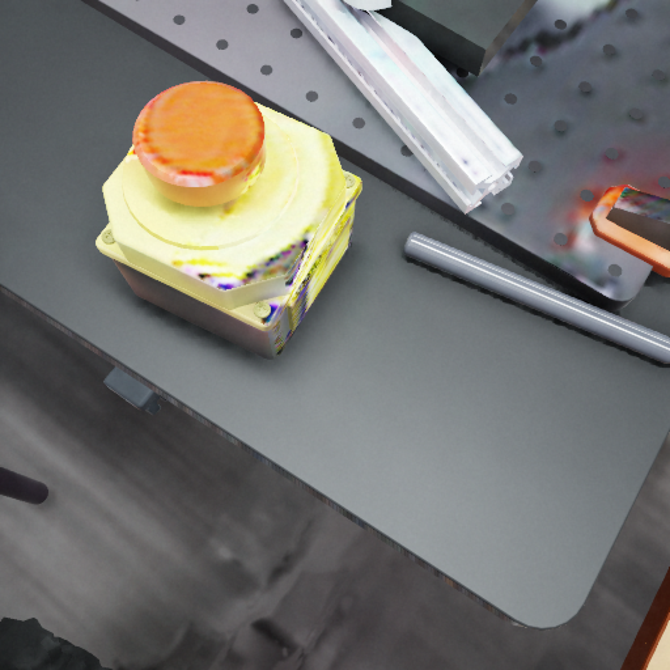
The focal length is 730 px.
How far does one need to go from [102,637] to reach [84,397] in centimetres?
37.5

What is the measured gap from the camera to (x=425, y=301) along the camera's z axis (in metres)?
0.319

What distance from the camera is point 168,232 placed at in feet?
0.801

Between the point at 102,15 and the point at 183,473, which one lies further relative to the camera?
the point at 183,473

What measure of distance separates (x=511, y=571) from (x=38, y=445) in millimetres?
1059

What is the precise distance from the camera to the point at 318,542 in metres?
1.146

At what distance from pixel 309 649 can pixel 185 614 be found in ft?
0.639

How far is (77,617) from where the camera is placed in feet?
3.620

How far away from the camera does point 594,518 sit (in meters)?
0.289

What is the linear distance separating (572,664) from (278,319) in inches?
40.86

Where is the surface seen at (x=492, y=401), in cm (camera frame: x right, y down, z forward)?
(6.5, 2.7, 30.4)

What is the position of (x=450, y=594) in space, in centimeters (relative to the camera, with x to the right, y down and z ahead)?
(17.8, 39.9, 112.6)

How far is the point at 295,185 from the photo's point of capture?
252mm

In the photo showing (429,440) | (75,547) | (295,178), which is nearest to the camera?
(295,178)

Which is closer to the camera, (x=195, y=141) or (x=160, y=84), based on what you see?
(x=195, y=141)

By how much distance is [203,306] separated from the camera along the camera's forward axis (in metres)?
0.275

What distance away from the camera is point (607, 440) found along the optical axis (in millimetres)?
300
